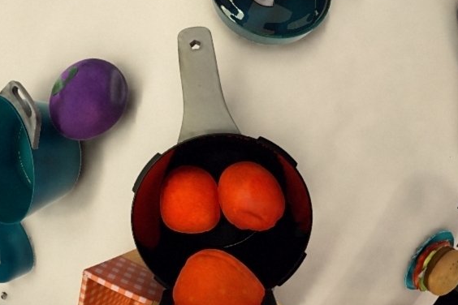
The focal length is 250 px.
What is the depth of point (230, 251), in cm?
21.0
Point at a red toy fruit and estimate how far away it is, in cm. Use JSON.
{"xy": [252, 191], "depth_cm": 16.7}
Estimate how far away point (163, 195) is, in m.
0.17
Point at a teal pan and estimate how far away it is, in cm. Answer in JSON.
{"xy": [239, 32], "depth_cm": 20.4}
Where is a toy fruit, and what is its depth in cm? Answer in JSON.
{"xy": [231, 301], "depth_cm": 8.0}
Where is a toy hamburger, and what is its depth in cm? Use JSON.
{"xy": [440, 268], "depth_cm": 18.3}
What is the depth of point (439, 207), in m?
0.23
